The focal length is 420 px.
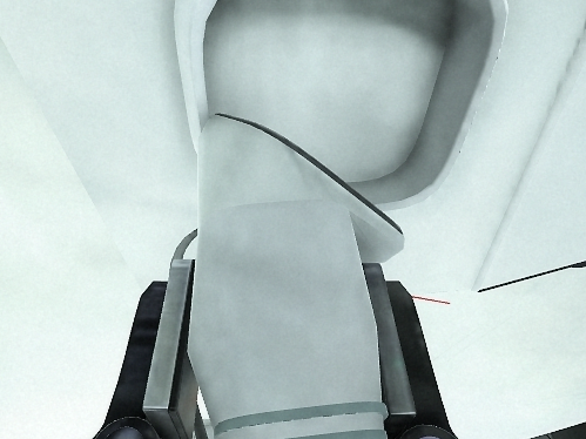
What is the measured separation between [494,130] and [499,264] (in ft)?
0.31

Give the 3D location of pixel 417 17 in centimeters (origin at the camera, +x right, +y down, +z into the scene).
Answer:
(3.6, -6.0, 12.6)

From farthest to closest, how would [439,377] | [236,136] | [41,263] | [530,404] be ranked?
[530,404]
[439,377]
[41,263]
[236,136]

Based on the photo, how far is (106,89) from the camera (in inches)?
5.80

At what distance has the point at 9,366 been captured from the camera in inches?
15.05

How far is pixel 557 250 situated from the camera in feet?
0.80

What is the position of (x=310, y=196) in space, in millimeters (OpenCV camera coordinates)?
(4, -5, 91)

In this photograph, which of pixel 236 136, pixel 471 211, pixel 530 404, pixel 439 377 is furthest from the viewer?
pixel 530 404

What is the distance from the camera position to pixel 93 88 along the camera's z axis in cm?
14.7

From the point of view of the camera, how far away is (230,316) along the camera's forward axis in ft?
0.24

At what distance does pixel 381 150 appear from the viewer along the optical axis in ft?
0.53

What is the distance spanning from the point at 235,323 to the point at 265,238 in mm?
18

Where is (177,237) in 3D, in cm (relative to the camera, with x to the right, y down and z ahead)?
(-5.8, 0.9, 20.8)

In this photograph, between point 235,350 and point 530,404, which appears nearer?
point 235,350

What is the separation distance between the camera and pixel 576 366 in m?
0.52

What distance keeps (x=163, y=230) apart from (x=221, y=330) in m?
0.14

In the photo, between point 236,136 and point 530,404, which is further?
point 530,404

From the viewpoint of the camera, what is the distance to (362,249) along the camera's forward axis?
111 mm

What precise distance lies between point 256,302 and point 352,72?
0.09 m

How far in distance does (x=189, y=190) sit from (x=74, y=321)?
225 millimetres

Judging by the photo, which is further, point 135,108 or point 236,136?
point 135,108

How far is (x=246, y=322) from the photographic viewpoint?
74 mm

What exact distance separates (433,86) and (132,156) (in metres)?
0.12
